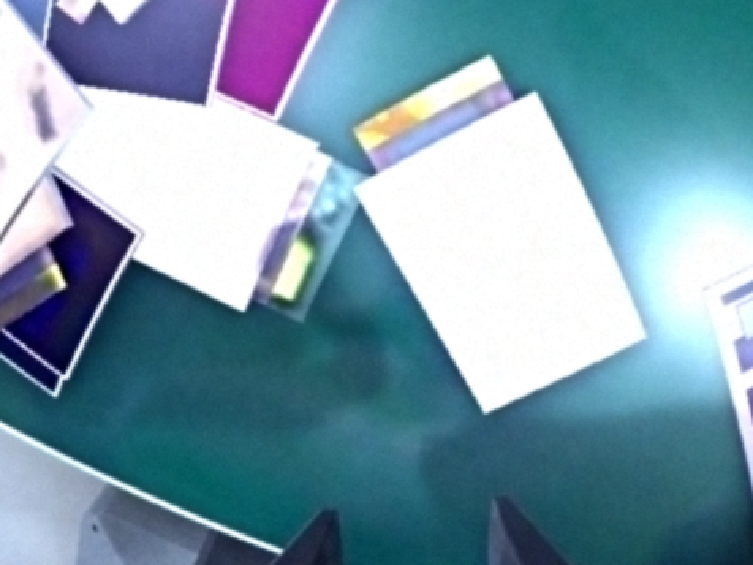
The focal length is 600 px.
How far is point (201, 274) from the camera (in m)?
0.135
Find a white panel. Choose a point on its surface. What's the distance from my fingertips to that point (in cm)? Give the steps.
Where the fingertips would meet: at (414, 526), depth: about 11.3 cm
White panel: at (443, 217), depth: about 12.8 cm
Ahead = object depth - fingertip depth = 12.8 - 11.3 = 1.5 cm
Right of the fingertips: about 0.6 cm
Down from the fingertips: about -6.3 cm
Total distance = sqrt(ahead^2 + right^2 + down^2) = sqrt(1.5^2 + 0.6^2 + (-6.3)^2) = 6.5 cm
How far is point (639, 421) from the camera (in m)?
0.152
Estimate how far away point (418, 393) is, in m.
0.150
